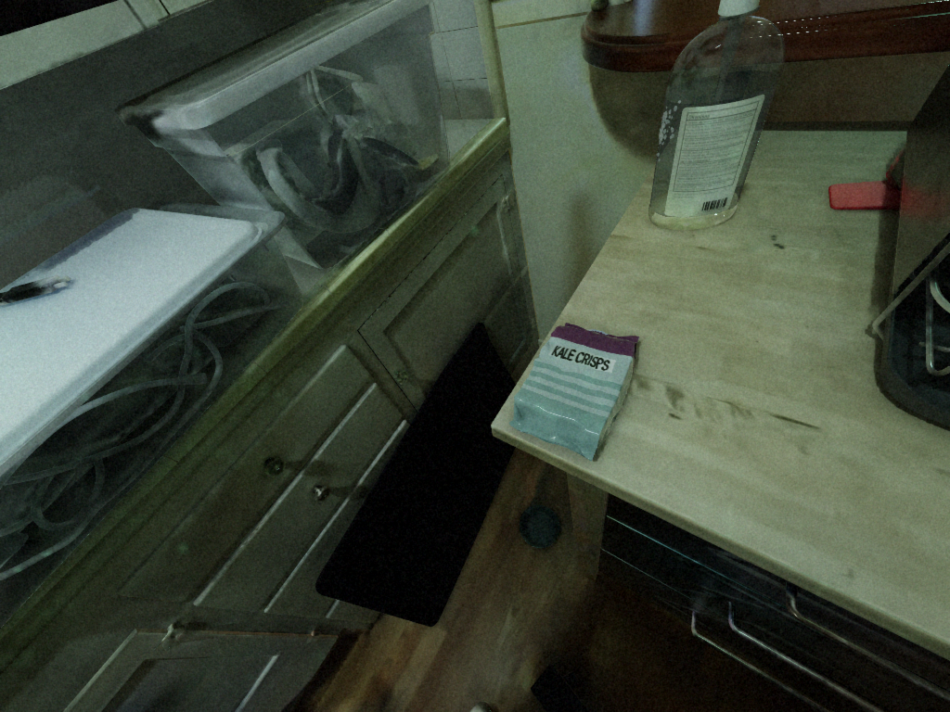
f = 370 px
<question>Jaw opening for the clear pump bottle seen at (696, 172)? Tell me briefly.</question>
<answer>About 10.7 cm across.</answer>
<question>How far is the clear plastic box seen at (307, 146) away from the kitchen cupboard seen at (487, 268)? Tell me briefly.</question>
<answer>About 58.8 cm.</answer>
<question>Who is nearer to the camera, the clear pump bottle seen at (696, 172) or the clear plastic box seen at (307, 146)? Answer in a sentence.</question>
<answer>The clear pump bottle is in front.</answer>
